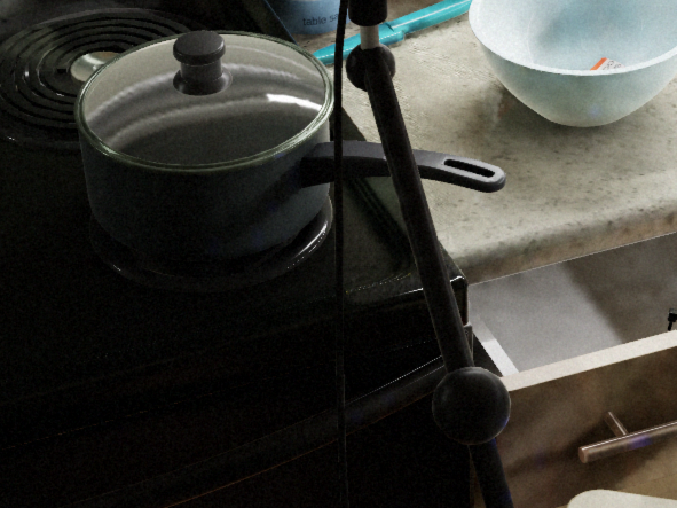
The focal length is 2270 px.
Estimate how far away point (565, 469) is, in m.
1.701
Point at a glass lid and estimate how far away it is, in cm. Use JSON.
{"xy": [210, 85], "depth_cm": 163.1}
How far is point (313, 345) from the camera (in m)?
1.594
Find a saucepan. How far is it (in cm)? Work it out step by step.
Location: (195, 217)
Edge pixels: (88, 198), (329, 187)
Size in the image = √((329 - 88)² + (198 - 187)²) = 241 px
True size ≈ 17.7 cm
Depth = focal length · true size / size in the image = 2270 · 17.7 / 241 = 166.7 cm
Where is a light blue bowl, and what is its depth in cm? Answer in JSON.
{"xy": [572, 5], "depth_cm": 189.7}
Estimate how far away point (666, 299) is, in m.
1.853
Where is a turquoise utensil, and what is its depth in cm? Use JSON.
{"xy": [456, 7], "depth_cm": 197.9}
